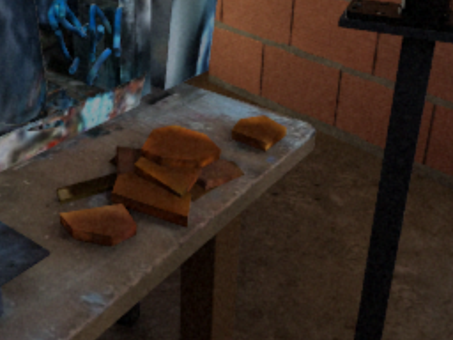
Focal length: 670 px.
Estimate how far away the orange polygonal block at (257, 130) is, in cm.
61.3
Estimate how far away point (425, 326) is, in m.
1.355
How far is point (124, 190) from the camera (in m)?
0.515
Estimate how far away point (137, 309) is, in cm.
134.5
